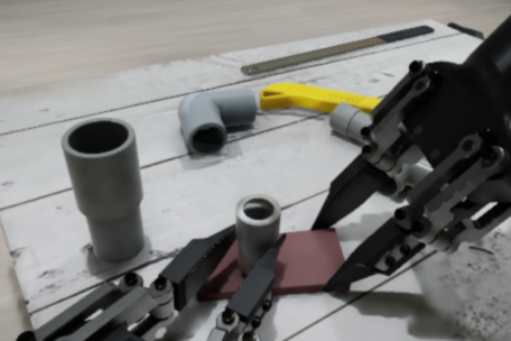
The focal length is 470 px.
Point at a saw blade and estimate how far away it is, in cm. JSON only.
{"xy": [396, 35], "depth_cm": 55.3}
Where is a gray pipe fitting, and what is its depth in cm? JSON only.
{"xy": [267, 213], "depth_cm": 25.1}
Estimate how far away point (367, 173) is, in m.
0.267
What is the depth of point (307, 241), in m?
0.280
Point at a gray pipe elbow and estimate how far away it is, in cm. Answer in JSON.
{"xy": [237, 107], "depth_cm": 36.7}
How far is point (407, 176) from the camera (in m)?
0.321
